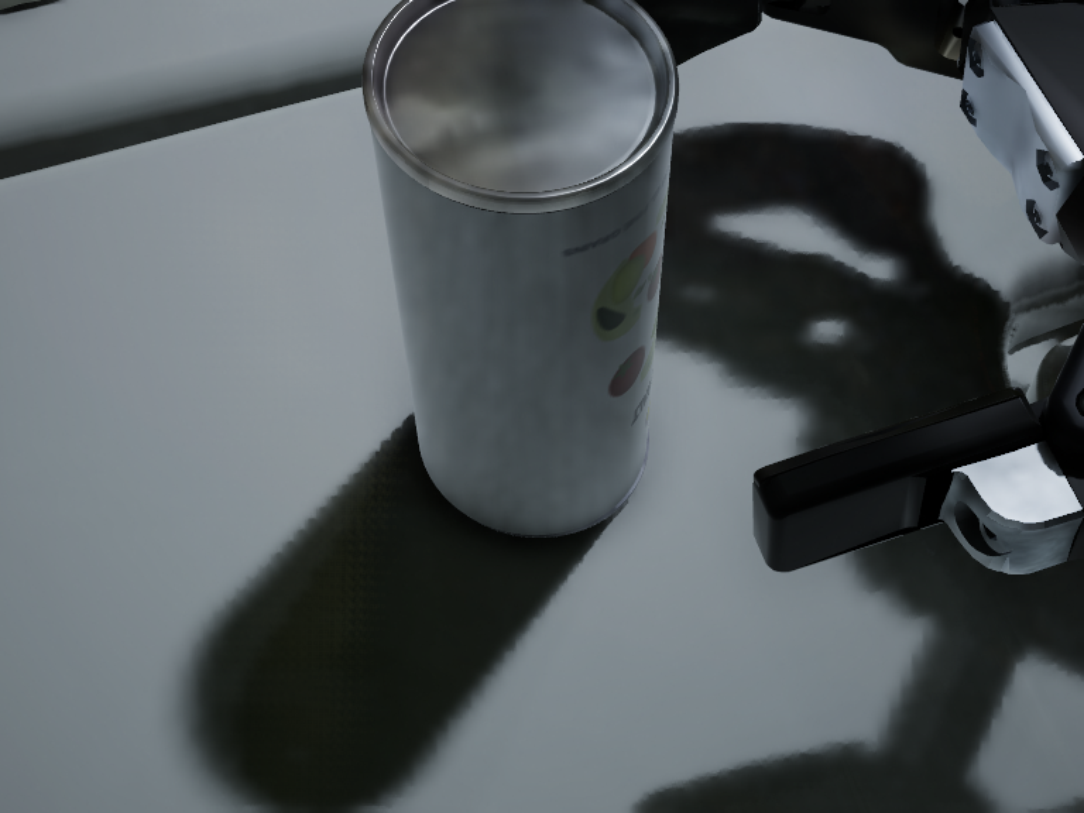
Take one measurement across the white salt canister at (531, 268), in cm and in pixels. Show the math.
Actual size ≈ 3.8 cm
Edges: (392, 268), (661, 268)
Apparent size = 661 - 392 = 269 px
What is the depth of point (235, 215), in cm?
31.7
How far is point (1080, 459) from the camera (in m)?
0.213
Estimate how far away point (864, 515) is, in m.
0.221
